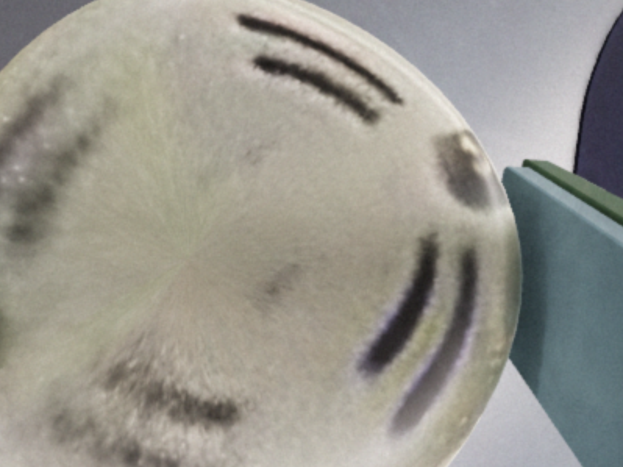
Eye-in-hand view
Compare point (472, 64) with point (185, 16): which one is closer to the camera?
Options: point (472, 64) | point (185, 16)
point (185, 16)
what is distance of point (395, 66) to the camera
Options: 6.7 in | 1.5 in | 4.1 in | 2.5 in
2.5 in
Please compute the straight-line distance between point (71, 310) and point (222, 399).
Options: 0.7 in | 2.4 in | 1.3 in
0.7 in
Any idea how far point (395, 66) is from point (185, 16)?
Options: 0.9 in | 0.5 in
0.9 in
If I drew a straight line from point (472, 64) to point (576, 72), how long would it be?
Options: 4.1 in | 2.1 in | 7.9 in | 1.1 in
4.1 in
camera to point (576, 72) distance pls
Options: 16.7 in | 25.0 in
16.7 in
